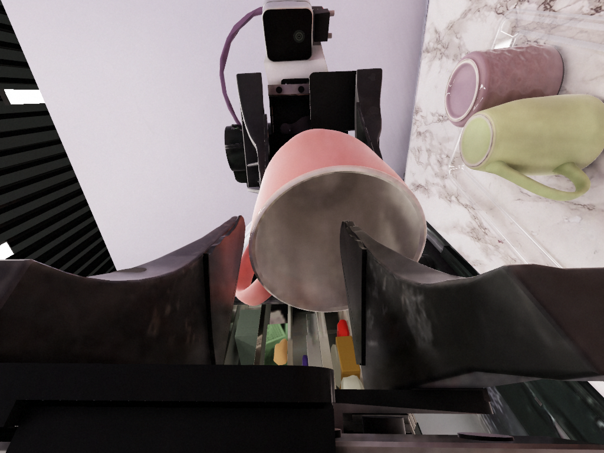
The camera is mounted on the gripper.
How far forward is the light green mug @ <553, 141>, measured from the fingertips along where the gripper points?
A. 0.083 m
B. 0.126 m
B. 0.126 m
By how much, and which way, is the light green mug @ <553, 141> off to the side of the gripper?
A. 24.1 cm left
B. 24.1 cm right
B. 24.1 cm right
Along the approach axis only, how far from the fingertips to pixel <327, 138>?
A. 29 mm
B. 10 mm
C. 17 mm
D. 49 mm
A. 29 mm
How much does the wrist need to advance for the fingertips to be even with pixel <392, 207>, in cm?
1.2 cm.
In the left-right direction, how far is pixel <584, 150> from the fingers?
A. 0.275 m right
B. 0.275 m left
A. 0.275 m right
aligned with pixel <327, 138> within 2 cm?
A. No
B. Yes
A. No
